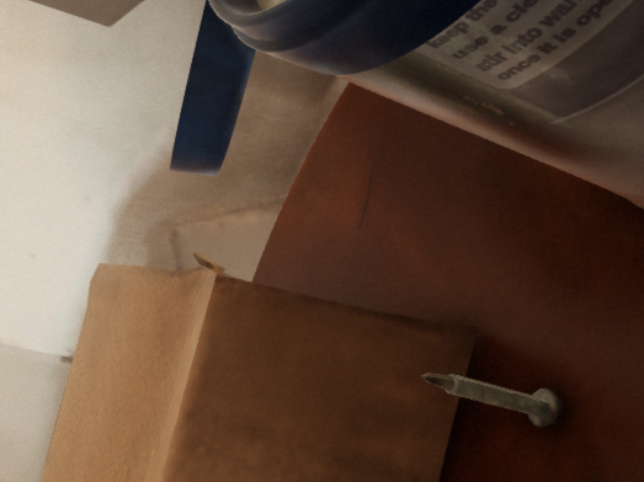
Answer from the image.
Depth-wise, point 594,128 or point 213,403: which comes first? point 594,128
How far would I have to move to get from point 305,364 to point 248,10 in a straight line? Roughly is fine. about 13 centimeters
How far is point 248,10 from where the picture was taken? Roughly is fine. about 20 centimeters
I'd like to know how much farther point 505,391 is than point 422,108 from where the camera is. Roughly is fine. about 6 centimeters
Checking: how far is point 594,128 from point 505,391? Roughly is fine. about 10 centimeters
